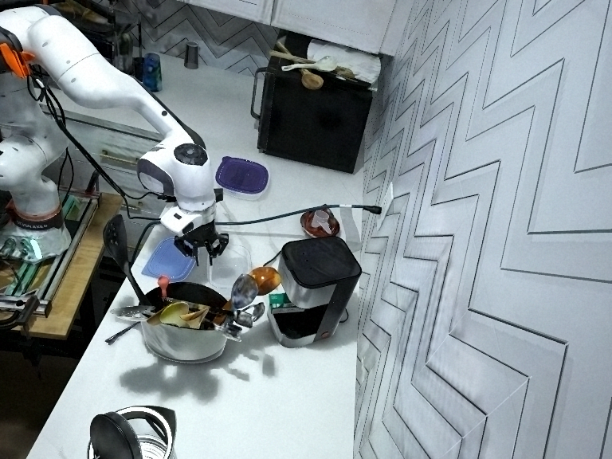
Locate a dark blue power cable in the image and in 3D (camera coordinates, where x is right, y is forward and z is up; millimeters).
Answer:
(346, 219), at (116, 1303, 29)

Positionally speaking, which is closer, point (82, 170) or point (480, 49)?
point (480, 49)

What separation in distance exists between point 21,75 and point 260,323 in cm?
76.8

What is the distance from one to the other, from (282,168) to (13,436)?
1.411m

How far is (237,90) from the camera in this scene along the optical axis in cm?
204.6

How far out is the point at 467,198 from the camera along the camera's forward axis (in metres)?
0.708

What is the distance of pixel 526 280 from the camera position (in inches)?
19.46

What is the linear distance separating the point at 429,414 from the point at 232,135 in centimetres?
137.5

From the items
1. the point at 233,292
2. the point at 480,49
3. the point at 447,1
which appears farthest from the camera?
the point at 447,1

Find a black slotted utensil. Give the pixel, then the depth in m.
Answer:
(119,258), 0.948 m

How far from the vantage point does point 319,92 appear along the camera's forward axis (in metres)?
1.527

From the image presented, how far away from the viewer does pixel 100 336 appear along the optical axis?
1.060 meters

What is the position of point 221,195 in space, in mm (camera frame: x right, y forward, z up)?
(-212, 1131, 85)

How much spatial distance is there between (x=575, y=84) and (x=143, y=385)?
968 millimetres

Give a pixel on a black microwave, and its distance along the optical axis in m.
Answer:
(319, 126), 1.615 m

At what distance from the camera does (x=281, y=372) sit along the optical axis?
1.095m

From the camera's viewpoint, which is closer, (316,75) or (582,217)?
(582,217)

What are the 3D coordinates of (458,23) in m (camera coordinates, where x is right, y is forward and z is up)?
(0.333, 0.985, 0.449)

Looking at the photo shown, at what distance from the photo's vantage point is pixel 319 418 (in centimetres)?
103.2

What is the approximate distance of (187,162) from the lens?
0.937m
